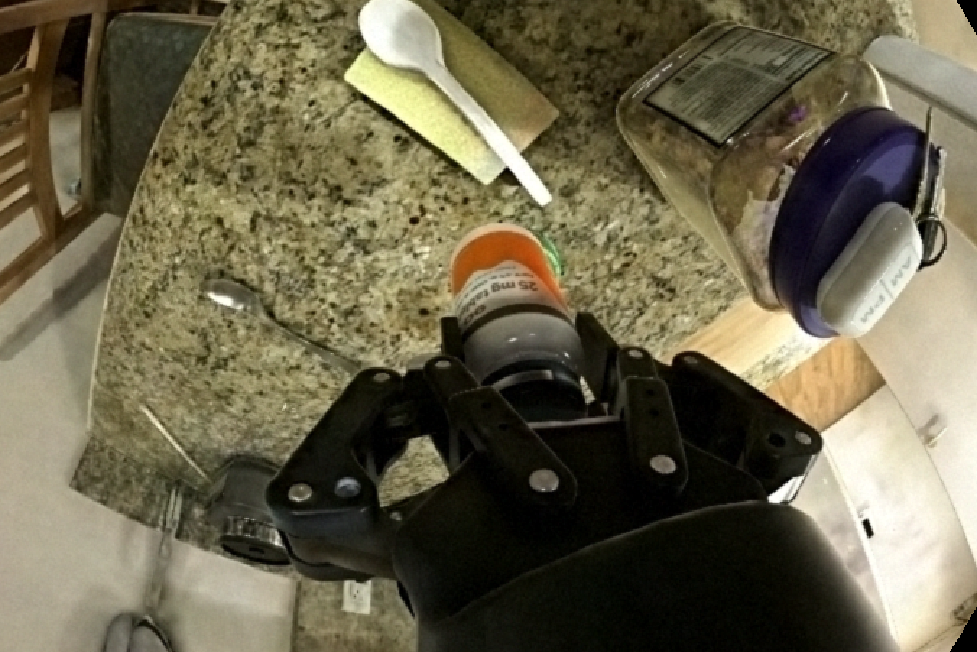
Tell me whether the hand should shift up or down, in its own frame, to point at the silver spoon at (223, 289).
down

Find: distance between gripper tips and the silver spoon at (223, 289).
0.266 m

